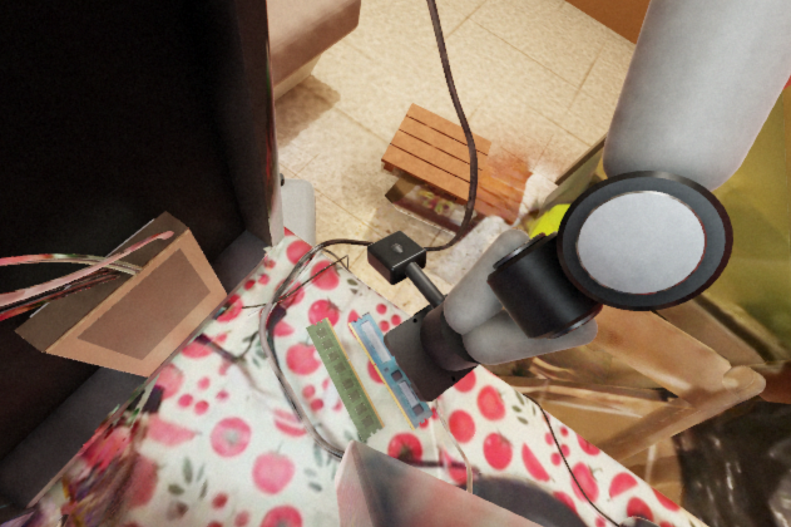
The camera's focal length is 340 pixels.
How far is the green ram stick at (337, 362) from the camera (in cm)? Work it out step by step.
Real size ≈ 13.1 cm
Edge pixels: (316, 322), (374, 434)
Size in pixels = √((374 - 316)² + (434 - 322)²) = 126 px
Distance from the camera = focal length · real size / size in pixels = 340 · 13.1 / 126 = 35.3 cm
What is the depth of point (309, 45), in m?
1.106
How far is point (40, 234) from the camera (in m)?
0.186
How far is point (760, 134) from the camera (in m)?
0.906
